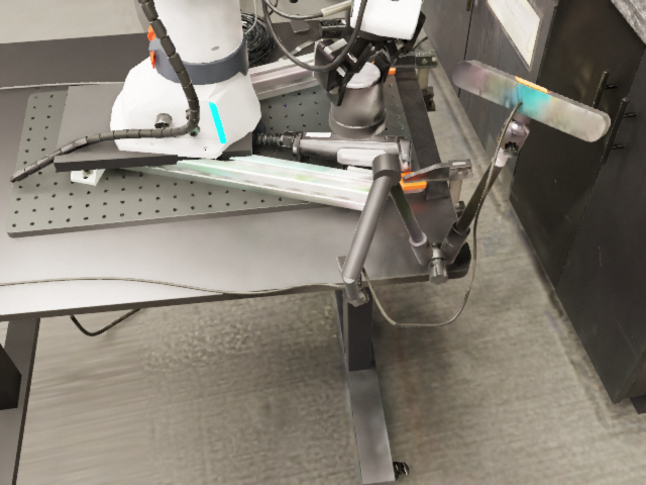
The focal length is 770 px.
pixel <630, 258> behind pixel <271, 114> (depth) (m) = 0.24
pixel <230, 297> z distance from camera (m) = 1.04
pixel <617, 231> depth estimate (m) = 1.52
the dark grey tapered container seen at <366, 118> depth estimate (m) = 0.94
